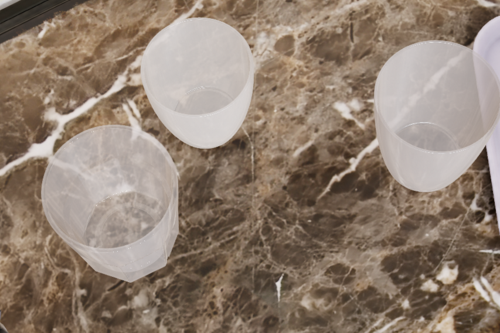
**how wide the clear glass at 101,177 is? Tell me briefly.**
In reality, the clear glass at 101,177 is 8.7 cm wide.

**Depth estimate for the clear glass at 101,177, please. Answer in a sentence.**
From the lens, the clear glass at 101,177 is about 75.1 cm away.

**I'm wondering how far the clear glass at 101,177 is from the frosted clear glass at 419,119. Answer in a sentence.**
The Euclidean distance from the frosted clear glass at 419,119 to the clear glass at 101,177 measures 22.2 cm.

